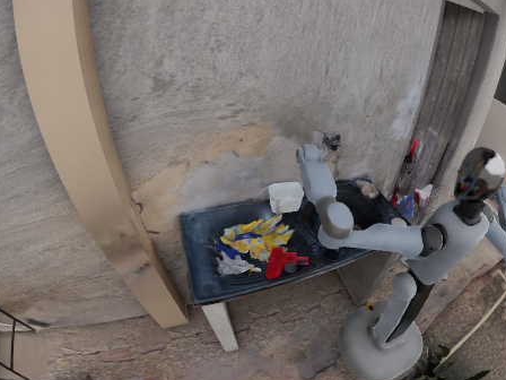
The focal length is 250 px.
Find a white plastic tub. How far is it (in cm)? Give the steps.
Location: (281, 195)
Edge pixels: (284, 182), (288, 212)
Span in the image = √((288 − 284)² + (212 − 182)²) = 30 px
Physical span ≈ 16.4 cm
Depth = focal length × physical span / span in the image = 250 × 16.4 / 30 = 136.7 cm
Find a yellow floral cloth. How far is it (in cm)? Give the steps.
Location: (259, 226)
Edge pixels: (232, 248), (294, 231)
Span in the image = √((294 − 232)² + (248 − 231)²) = 64 px
Physical span ≈ 32.6 cm
Depth = focal length × physical span / span in the image = 250 × 32.6 / 64 = 127.3 cm
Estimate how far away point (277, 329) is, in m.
1.702
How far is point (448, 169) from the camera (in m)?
1.999
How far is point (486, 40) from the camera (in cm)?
121.6
